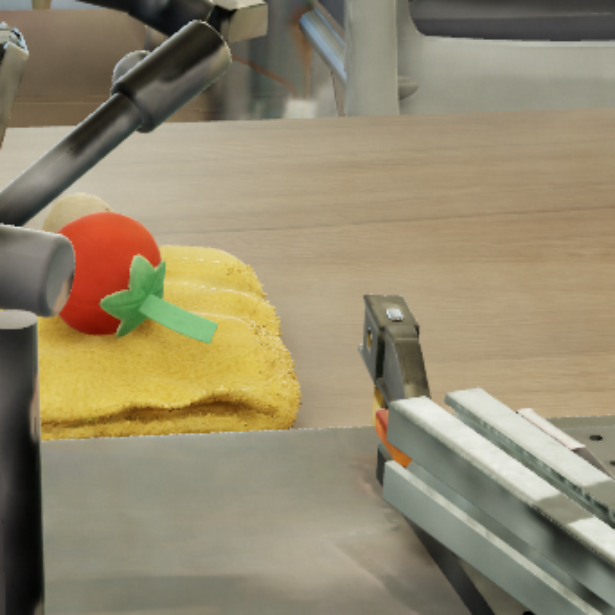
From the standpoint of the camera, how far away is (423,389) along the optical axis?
5.429 feet

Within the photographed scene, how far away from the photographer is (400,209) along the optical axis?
7.019 ft

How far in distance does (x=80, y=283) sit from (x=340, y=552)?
0.320m

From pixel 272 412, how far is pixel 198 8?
0.414m

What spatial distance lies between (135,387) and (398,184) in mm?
357

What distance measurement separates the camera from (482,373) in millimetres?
1942

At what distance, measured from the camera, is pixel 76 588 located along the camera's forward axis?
1.546 meters

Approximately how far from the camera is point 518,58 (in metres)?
3.201

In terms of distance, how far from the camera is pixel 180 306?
1937 mm

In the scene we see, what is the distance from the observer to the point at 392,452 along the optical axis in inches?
64.51

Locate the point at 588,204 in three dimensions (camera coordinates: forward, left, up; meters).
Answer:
(2.160, -0.140, 0.052)

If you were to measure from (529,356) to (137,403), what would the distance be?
0.697 feet

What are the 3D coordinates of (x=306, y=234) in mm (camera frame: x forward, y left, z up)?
(2100, 0, 35)

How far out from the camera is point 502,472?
1.534 meters

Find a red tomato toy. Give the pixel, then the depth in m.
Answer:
(126, 279), 1.873 m
